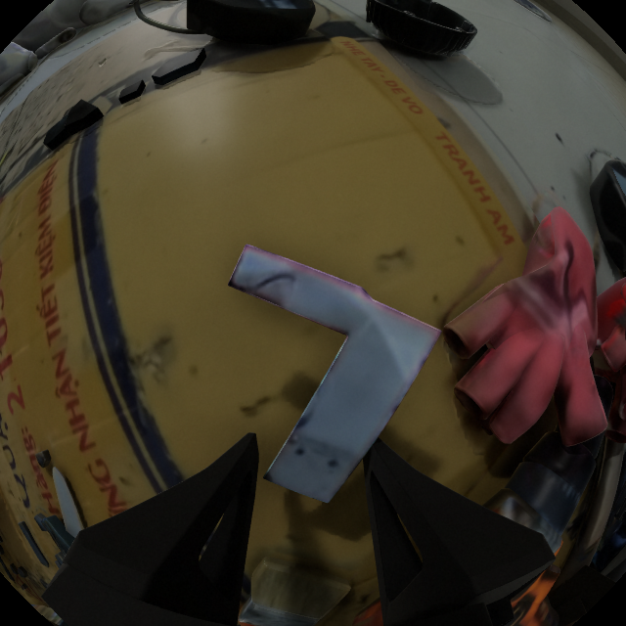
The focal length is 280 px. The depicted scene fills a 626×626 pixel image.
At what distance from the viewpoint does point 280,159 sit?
0.477ft

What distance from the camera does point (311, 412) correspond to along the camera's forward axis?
91 mm

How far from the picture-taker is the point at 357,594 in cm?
10.6

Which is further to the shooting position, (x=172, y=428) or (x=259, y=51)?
(x=259, y=51)

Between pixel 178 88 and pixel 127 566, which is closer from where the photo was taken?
pixel 127 566

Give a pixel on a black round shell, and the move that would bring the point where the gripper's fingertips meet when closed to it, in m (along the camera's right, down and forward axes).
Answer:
(442, 27), offset (0.125, -0.326, 0.047)

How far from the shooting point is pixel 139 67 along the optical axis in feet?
0.56

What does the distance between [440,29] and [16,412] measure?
492 mm

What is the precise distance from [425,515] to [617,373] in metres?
0.20

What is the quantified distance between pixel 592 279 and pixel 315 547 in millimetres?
258

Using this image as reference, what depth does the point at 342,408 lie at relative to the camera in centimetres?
8.9

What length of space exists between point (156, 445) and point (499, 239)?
0.23 metres

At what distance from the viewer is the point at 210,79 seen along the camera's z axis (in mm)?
159

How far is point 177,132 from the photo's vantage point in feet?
0.47

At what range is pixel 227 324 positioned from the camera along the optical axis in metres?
0.13

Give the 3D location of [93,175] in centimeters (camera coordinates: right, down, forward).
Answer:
(-15.7, -9.8, 13.9)

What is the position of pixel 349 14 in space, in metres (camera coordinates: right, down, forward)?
(0.048, -0.392, 0.213)

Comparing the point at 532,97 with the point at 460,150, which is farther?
the point at 532,97

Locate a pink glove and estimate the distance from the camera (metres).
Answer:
(532, 337), 0.109 metres
